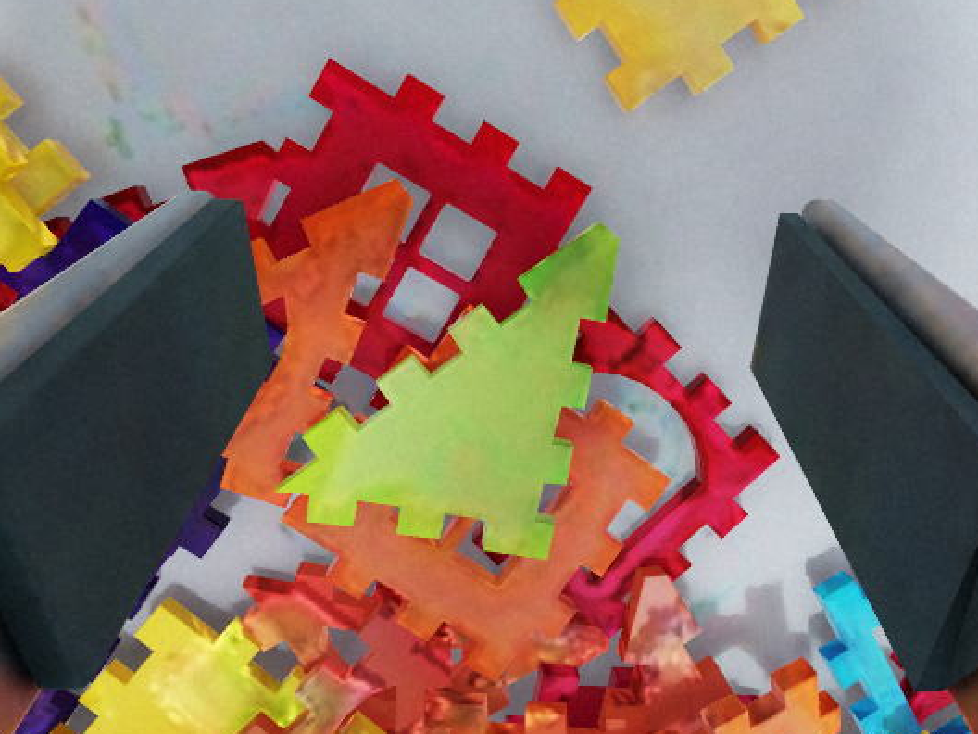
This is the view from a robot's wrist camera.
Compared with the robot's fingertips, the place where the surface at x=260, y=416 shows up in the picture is lower.
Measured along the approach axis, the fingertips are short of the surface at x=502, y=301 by 3.3 cm.
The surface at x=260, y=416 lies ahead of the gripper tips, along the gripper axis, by 1.8 cm.
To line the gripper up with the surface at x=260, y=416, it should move 4.0 cm left and 3.1 cm down.
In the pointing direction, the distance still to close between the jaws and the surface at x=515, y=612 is 1.0 cm.
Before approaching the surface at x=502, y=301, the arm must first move 0.2 cm left and 1.9 cm down.
